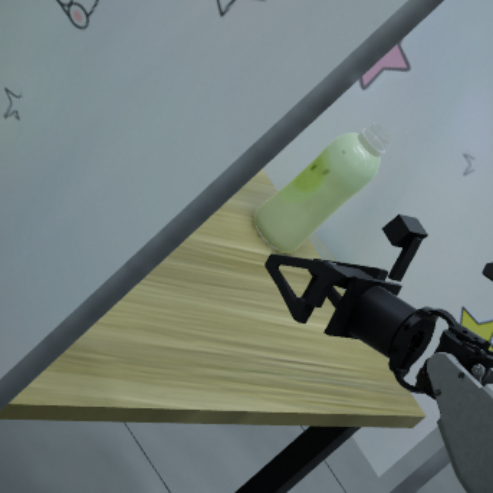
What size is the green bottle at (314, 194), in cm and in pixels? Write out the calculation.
Real size ≈ 20.3 cm
Edge pixels: (265, 240), (385, 129)
Size in the image = sqrt((385 - 265)^2 + (240 - 129)^2) = 163 px
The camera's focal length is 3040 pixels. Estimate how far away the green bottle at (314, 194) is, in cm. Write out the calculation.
Distance from the camera = focal length * real size / size in the image = 3040 * 20.3 / 163 = 378.6 cm
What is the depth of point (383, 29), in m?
2.696
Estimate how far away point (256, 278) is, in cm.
368.7
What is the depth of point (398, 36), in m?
2.695
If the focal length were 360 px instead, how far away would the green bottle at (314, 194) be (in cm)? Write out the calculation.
Distance from the camera = focal length * real size / size in the image = 360 * 20.3 / 163 = 44.8 cm
